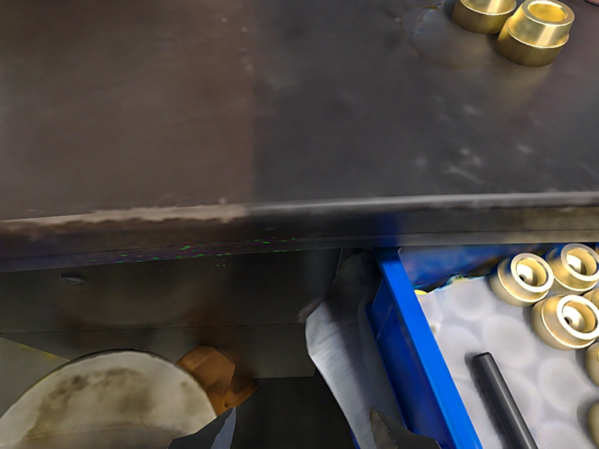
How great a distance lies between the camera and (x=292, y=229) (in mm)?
200

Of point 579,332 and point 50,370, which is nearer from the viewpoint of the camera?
point 579,332

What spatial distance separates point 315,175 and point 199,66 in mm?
121

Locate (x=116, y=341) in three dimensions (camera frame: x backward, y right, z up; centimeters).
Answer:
(-48.7, -24.9, -15.9)

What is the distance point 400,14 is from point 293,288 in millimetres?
243

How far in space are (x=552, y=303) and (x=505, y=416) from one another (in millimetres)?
91

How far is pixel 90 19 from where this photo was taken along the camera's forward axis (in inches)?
10.69

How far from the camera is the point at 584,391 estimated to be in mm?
260

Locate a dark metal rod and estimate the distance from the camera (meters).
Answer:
[514,416], 0.239 meters

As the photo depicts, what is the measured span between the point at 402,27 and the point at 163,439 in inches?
18.63

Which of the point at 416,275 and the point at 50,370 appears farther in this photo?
the point at 50,370

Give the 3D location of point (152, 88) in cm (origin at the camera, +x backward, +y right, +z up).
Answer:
(-23.1, -9.5, 8.8)

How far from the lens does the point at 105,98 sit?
0.226 meters

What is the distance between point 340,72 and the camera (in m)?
0.239

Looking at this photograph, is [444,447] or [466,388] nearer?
[444,447]

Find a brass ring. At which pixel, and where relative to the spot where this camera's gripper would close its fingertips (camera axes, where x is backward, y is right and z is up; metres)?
[534,28], offset (-0.086, 0.147, 0.197)

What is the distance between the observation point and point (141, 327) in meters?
0.427

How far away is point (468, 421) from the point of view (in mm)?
189

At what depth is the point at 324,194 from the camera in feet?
0.617
